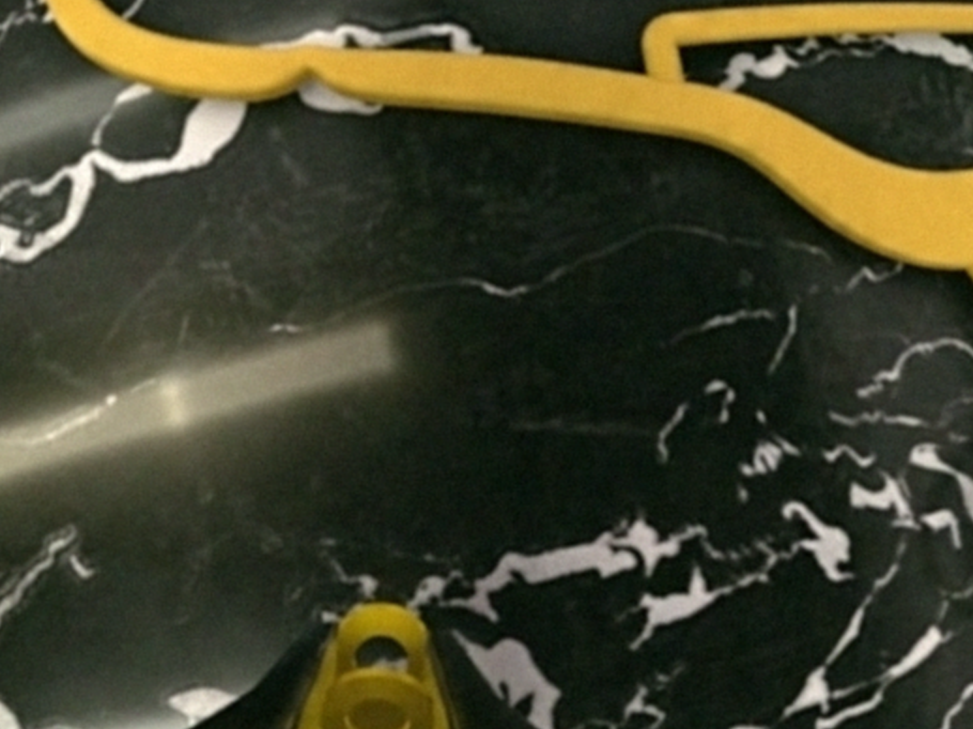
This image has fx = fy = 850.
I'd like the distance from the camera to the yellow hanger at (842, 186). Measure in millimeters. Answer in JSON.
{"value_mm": 163}

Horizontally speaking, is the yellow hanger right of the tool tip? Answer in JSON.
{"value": true}

